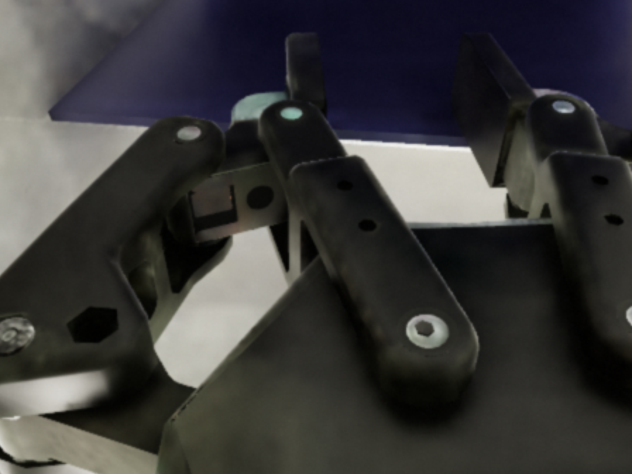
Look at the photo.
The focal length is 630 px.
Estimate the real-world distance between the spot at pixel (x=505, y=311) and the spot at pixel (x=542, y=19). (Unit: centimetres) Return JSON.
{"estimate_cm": 15}
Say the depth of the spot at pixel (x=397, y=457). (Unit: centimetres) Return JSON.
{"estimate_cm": 7}
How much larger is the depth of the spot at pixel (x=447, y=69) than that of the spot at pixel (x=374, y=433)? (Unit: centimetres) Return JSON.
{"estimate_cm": 11}
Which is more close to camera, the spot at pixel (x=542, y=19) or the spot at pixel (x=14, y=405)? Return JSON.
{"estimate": "spot at pixel (x=14, y=405)"}
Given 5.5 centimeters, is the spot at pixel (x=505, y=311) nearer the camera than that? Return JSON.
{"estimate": false}
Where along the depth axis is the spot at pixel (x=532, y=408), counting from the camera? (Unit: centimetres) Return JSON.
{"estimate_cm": 7}
